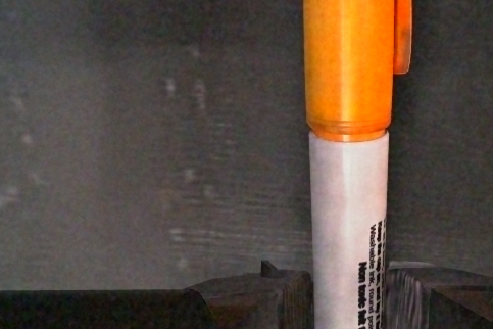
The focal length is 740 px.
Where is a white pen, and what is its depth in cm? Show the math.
Pixel: (362, 173)
Edge pixels: (312, 230), (385, 230)
Span in the image = 385 − 312 = 73 px
Real span ≈ 1.2 cm
Distance = focal length × real span / span in the image = 740 × 1.2 / 73 = 12.2 cm
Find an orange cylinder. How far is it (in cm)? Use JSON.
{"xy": [365, 0], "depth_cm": 10.4}
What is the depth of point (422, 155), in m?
0.15
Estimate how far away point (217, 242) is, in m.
0.15
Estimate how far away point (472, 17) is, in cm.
14.5
